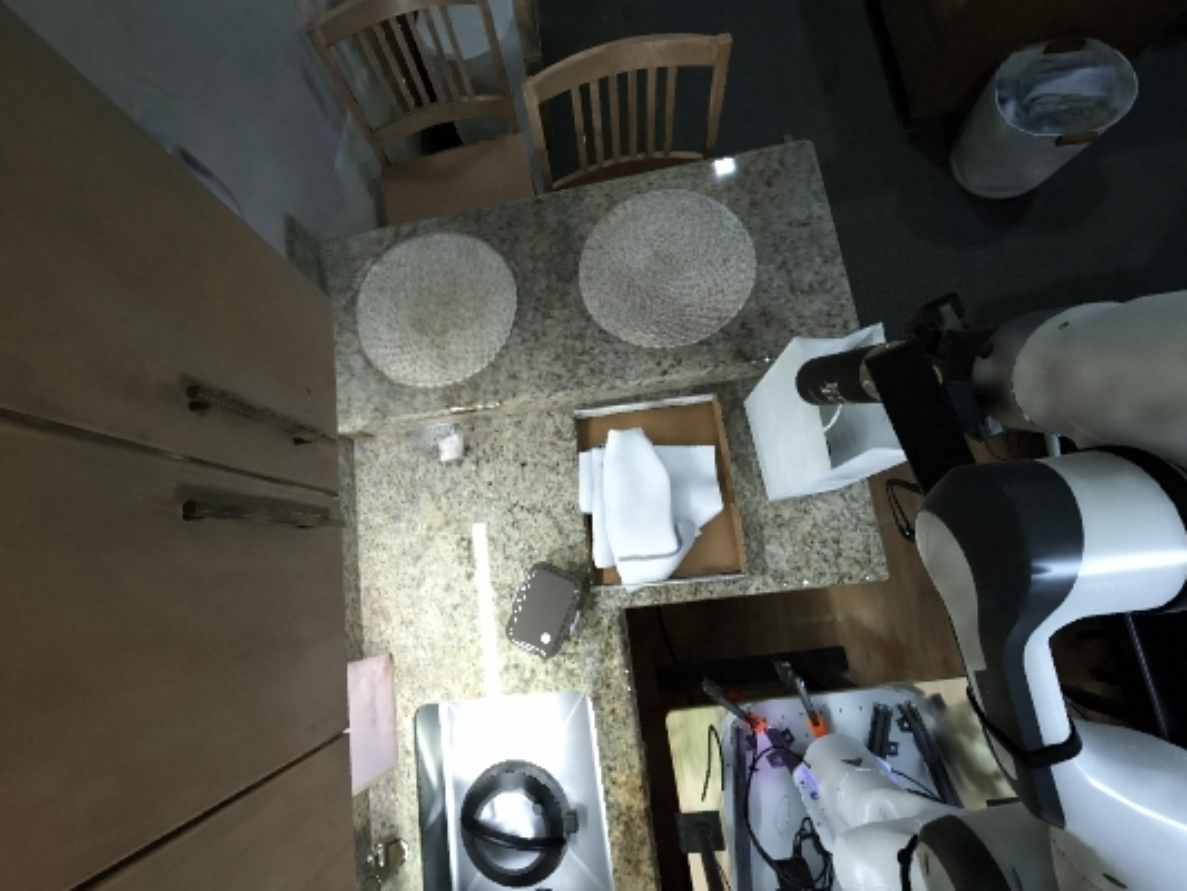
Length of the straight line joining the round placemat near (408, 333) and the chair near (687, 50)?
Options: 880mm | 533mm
880mm
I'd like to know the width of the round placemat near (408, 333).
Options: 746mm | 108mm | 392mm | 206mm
392mm
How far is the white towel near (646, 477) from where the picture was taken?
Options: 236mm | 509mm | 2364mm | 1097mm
1097mm
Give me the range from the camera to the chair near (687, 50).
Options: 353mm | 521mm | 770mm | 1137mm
1137mm
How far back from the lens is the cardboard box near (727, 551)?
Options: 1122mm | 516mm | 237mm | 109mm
1122mm
